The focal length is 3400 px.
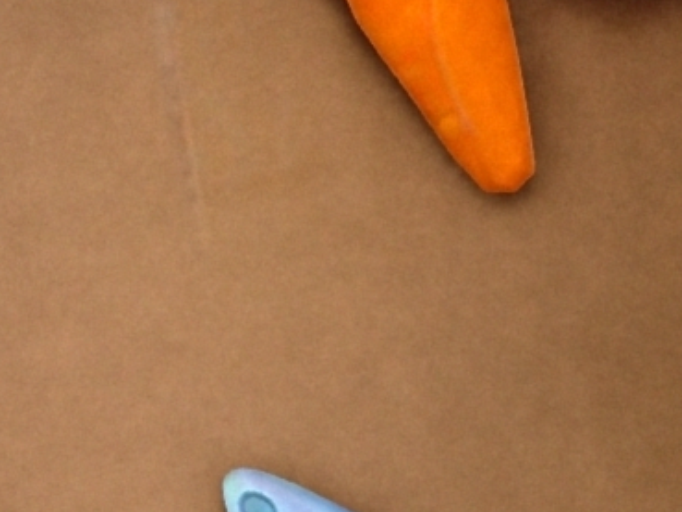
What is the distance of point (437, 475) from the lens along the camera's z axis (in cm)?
56.0

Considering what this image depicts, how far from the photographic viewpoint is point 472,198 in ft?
1.883

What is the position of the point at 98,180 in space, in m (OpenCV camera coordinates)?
(-0.041, -0.013, 0.571)

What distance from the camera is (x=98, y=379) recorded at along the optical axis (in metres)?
0.563

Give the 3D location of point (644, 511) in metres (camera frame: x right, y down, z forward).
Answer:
(0.050, 0.042, 0.562)

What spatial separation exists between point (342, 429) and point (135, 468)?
0.114 ft

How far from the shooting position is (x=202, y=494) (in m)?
0.558

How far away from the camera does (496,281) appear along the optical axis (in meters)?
0.570

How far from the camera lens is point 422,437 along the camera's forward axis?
0.561 meters

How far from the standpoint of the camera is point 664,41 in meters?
0.587

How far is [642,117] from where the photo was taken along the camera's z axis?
582 millimetres

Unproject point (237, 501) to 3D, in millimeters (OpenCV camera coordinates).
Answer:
(-17, 40, 550)

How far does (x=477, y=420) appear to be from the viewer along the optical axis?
0.563m
